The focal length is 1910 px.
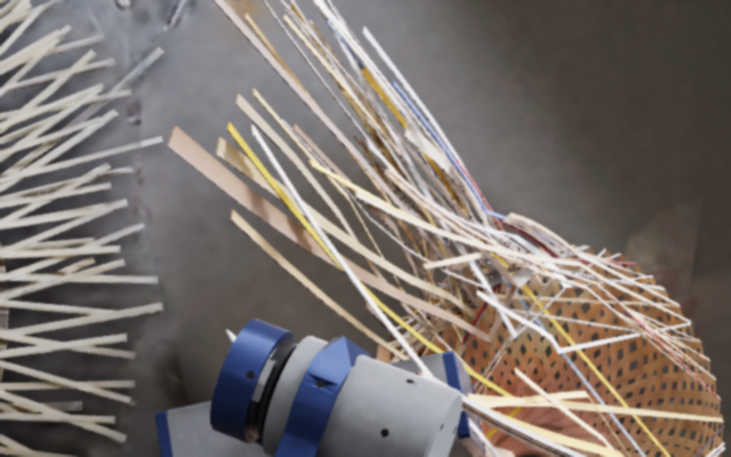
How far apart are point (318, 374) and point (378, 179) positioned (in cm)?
23.4

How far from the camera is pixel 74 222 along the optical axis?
4.188ft

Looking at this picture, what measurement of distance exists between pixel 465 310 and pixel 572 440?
0.14 meters

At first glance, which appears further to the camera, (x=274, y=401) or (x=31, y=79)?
(x=31, y=79)

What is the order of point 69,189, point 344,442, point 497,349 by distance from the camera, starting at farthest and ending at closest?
point 69,189
point 497,349
point 344,442

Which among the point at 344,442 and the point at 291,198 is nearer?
the point at 344,442

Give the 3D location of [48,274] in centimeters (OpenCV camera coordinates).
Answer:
(-21.0, 3.1, 126.3)

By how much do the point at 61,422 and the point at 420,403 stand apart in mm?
502

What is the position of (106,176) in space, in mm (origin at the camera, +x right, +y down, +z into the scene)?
(-176, -35, 1293)

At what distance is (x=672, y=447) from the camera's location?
3.778 ft

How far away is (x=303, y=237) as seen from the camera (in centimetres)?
89.6

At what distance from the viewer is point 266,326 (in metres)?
0.81

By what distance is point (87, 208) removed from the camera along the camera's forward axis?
128.1cm

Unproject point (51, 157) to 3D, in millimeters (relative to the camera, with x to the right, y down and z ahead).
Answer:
(-213, -49, 1297)

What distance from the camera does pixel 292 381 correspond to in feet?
2.58

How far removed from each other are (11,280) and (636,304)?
0.43m

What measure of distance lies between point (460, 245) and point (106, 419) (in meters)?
0.30

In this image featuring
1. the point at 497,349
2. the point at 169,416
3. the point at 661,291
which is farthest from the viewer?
the point at 497,349

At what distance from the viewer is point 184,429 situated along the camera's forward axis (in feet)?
3.12

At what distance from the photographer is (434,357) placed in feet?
3.09

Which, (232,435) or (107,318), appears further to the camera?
(107,318)

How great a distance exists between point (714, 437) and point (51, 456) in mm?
435

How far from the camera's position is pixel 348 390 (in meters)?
0.78
